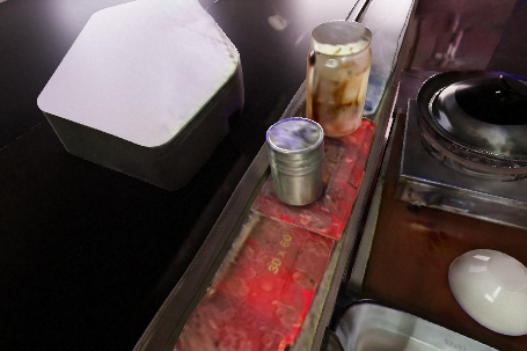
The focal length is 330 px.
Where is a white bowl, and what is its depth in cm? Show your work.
Location: (488, 299)
Edges: (471, 317), (523, 265)
Size in pixels = √((523 - 471)² + (317 - 265)²) = 74 px
Actual size ≈ 12.7 cm
Distance from the camera = focal length · actual size / size in pixels = 330 · 12.7 / 74 = 56.6 cm
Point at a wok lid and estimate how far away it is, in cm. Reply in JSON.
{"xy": [473, 119], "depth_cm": 64.9}
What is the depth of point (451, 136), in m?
0.651
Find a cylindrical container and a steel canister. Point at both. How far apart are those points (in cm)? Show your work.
Cylindrical container: pixel (339, 115), depth ≈ 38.0 cm
Steel canister: pixel (292, 165), depth ≈ 29.4 cm
Difference across the image ≈ 8.1 cm
Depth difference = 38.0 - 29.4 = 8.6 cm
Distance = √(difference across the image² + depth difference²) = √(8.1² + 8.6²) = 11.8 cm
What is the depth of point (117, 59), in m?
0.445
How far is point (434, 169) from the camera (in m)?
0.695
